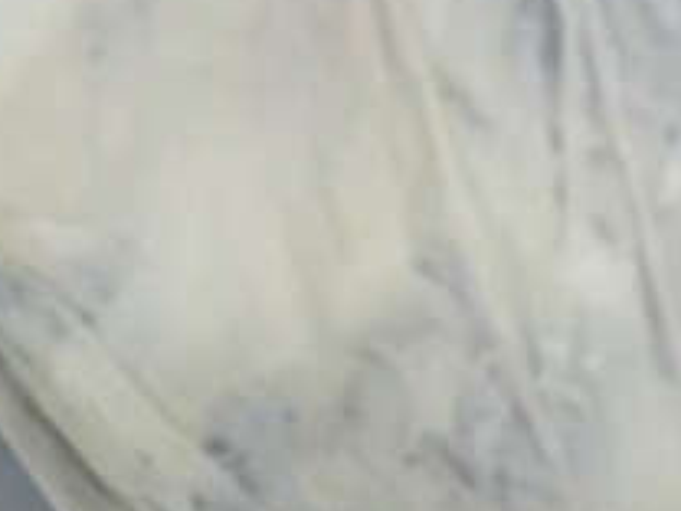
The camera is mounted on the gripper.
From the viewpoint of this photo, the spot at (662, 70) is 278 mm away.
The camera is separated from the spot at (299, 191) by 283 mm.
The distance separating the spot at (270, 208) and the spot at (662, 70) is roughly 89 mm.
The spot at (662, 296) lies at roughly 279 mm from the camera.
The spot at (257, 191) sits 285 mm from the camera.
